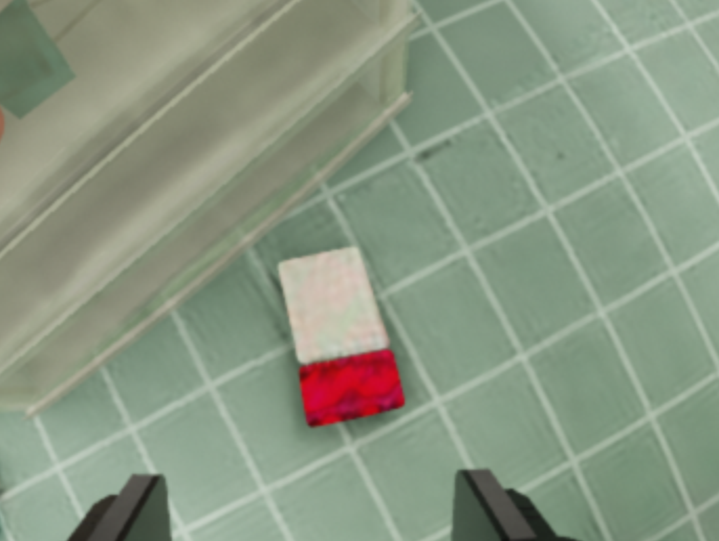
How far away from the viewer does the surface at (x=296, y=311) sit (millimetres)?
261 mm
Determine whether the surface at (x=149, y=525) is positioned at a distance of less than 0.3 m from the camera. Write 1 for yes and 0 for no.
1
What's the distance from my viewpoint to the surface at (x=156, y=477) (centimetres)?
13.5 cm
